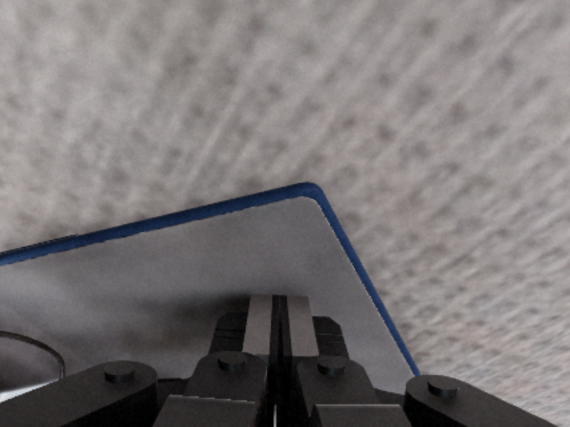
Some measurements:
[INFO] lens-to-spot at pixel (323, 306) distance: 15.9 centimetres
[INFO] foreground pick, the spot at pixel (370, 312) vs the spot at pixel (252, 211): the spot at pixel (252, 211)
[INFO] depth reading for the spot at pixel (474, 424): 9.7 centimetres
[INFO] the spot at pixel (38, 254) to the spot at pixel (323, 306) dist: 6.7 centimetres
[INFO] distant one of the spot at pixel (23, 423), the spot at pixel (38, 254): the spot at pixel (38, 254)
[INFO] the spot at pixel (98, 420) z-depth: 9.6 centimetres
[INFO] range the spot at pixel (252, 211) to the spot at pixel (98, 420): 5.1 centimetres
